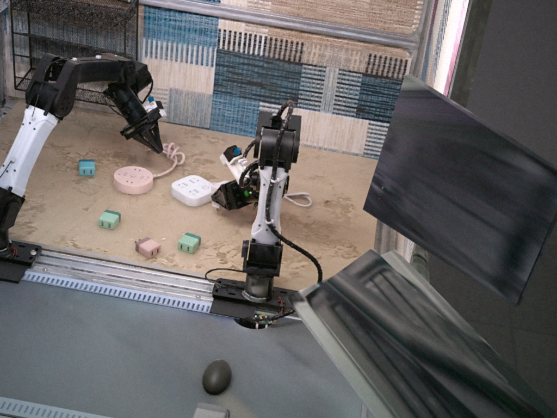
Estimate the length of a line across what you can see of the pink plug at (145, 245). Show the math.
True size: about 5.5 cm
Opposite edges: (138, 241), (158, 254)
Apparent size = sqrt((158 - 138)^2 + (254 - 241)^2) = 24 px
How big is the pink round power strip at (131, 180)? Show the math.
True size: about 10.0 cm
Opposite edges: (113, 180), (152, 180)
Apparent size = 152 - 113 = 39 px
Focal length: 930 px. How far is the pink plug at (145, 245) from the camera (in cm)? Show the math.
Depth = focal length * true size / apparent size = 930 * 5.5 / 24 = 213.1 cm
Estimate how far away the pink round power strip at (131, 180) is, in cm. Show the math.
Depth = focal length * true size / apparent size = 930 * 10.0 / 39 = 238.5 cm
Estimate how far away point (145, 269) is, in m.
2.146
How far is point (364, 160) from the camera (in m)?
2.711
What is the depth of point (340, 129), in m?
2.733
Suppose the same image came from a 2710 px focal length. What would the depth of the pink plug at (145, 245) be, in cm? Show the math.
Depth = focal length * true size / apparent size = 2710 * 5.5 / 24 = 621.0 cm
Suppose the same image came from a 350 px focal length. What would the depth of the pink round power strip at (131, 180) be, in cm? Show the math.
Depth = focal length * true size / apparent size = 350 * 10.0 / 39 = 89.7 cm
